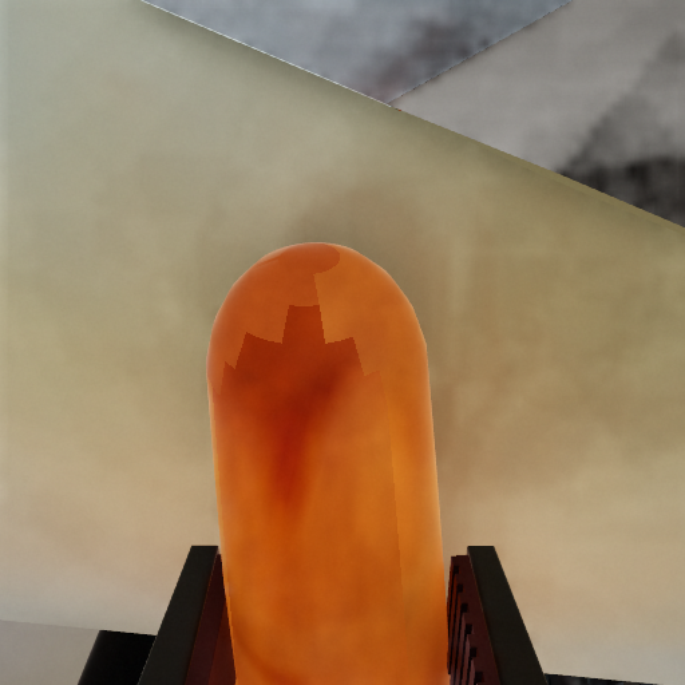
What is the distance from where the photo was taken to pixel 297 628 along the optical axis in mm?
93

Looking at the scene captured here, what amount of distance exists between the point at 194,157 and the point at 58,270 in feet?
0.116

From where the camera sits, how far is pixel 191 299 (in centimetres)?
11.8

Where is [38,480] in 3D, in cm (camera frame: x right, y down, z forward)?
(-7.2, 3.3, 16.0)

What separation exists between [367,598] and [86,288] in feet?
0.233

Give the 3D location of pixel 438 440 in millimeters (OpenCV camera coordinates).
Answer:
(19, 20, 137)

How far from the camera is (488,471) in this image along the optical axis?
0.142 m

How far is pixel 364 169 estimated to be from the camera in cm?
9.8

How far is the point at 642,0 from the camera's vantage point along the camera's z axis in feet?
0.231

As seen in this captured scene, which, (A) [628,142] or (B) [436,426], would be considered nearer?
(A) [628,142]

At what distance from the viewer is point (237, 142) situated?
0.097m

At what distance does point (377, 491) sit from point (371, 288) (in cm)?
2.5

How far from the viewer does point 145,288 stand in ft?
0.384

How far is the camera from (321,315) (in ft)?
0.236

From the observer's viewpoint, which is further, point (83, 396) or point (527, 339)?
point (83, 396)

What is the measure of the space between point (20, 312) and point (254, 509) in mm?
68

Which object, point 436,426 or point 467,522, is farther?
point 467,522
